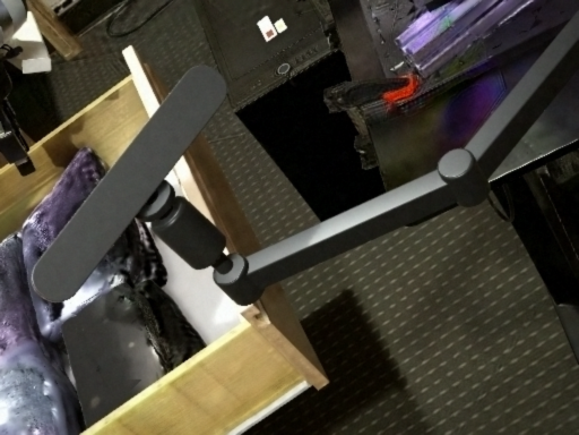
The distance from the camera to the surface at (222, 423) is one hundred twenty-nine centimetres.
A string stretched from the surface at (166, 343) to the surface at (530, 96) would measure eighty-seven centimetres.
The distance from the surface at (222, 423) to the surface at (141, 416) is eleven centimetres.
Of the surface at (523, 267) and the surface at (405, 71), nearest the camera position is the surface at (405, 71).
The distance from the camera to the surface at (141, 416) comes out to one hundred twenty-three centimetres.
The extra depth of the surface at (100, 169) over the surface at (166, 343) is twenty-five centimetres.
